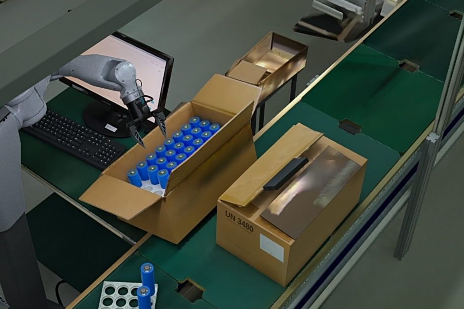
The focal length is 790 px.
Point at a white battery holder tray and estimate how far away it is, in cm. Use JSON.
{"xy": [114, 283], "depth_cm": 258.5}
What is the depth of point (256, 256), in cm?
263.0
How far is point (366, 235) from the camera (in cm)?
327.8
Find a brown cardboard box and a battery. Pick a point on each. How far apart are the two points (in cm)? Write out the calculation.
Brown cardboard box: pixel (298, 193), depth ~ 261.4 cm
Battery: pixel (143, 300), depth ~ 242.0 cm
Offset across the image ~ 57.5 cm
Depth offset = 261.4 - 242.0 = 19.4 cm
Total distance = sqrt(offset across the image**2 + depth offset**2) = sqrt(57.5**2 + 19.4**2) = 60.7 cm
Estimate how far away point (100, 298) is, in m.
2.542
